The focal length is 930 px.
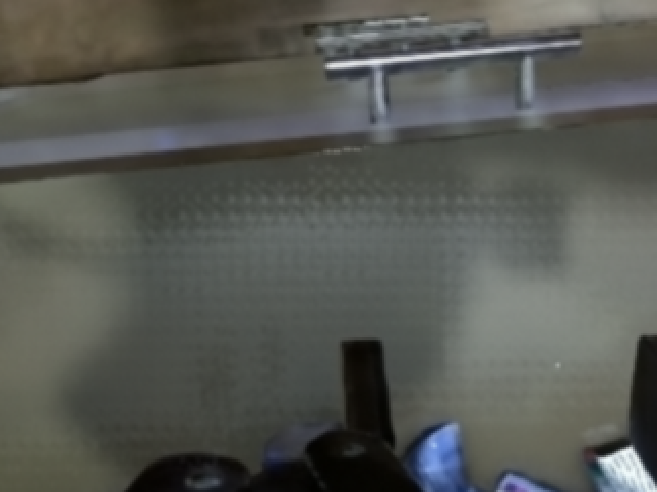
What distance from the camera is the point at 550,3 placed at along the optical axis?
1.254 meters

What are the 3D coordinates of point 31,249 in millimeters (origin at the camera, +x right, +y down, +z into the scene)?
(-111, 2, 359)

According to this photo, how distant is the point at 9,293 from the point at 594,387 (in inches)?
9.32

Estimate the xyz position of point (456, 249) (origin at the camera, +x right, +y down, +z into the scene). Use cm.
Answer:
(5.0, 0.1, 36.5)

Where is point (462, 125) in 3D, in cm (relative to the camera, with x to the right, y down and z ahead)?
(5.5, -4.9, 38.1)

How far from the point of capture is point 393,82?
664 millimetres

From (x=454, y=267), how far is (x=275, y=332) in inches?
2.97

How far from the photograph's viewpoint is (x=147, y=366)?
37.3cm

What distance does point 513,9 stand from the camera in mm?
1255

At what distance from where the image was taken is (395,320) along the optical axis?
0.371m

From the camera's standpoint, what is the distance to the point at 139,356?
1.219 ft

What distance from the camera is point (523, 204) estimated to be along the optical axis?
1.184 ft

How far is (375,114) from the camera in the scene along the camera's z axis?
18.54 inches

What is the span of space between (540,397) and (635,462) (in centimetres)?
4.8

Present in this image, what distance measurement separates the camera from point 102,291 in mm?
364
